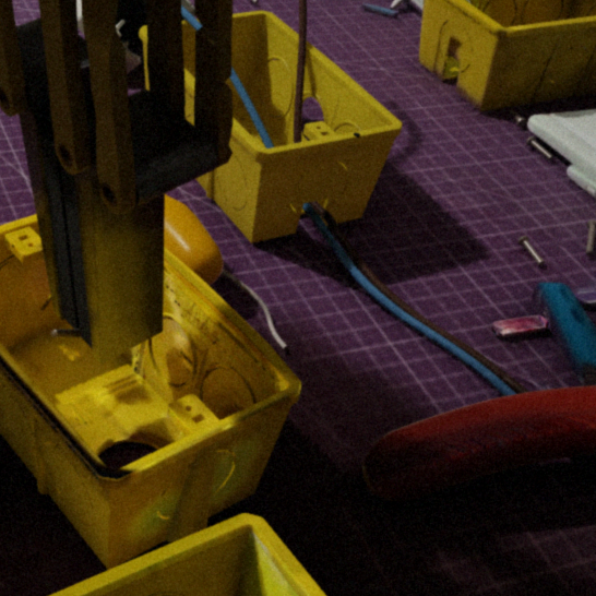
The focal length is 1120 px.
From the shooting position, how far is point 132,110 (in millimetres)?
261

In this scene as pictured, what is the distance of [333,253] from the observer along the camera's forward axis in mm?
431

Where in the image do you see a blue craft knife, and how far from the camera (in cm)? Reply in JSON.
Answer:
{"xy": [587, 356], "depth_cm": 39.3}

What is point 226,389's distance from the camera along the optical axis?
1.073 ft

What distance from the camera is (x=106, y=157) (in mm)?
239

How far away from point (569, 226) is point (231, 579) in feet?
0.84

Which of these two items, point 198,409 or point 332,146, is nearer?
point 198,409

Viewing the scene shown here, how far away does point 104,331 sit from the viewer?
11.97 inches

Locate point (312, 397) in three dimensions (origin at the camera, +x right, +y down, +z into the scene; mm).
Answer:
(5, 32, 367)

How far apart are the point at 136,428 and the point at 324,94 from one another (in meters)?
0.18

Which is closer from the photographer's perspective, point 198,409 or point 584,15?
point 198,409

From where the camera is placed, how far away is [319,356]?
0.38 metres

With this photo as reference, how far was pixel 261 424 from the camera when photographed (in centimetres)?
30.2

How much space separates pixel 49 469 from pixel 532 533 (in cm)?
14.2

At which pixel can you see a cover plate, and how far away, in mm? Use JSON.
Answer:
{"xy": [569, 134], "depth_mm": 513}

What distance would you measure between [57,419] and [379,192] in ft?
0.74

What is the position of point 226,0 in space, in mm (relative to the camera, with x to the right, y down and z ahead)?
(-15, -62, 231)

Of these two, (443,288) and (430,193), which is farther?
(430,193)

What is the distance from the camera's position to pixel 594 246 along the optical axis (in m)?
0.46
